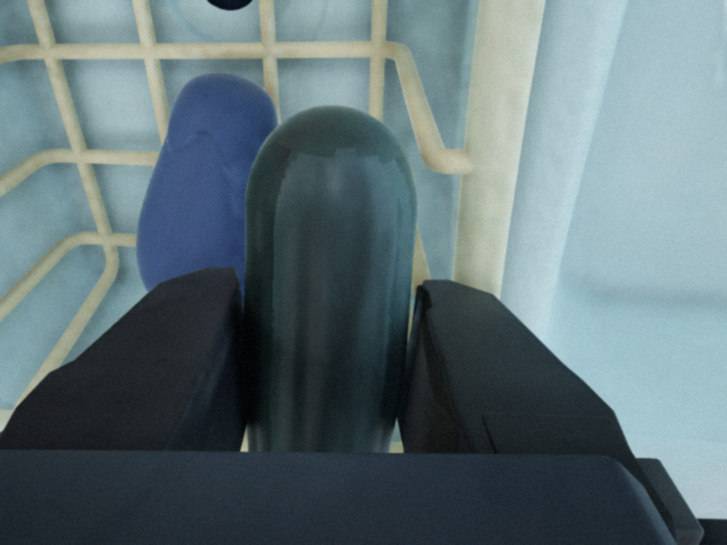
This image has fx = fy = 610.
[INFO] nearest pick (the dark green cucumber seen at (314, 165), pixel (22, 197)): the dark green cucumber seen at (314, 165)
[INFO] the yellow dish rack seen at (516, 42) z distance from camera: 7.4 centimetres
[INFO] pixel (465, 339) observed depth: 7.5 centimetres
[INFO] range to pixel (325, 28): 13.4 centimetres
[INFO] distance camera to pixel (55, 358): 14.6 centimetres
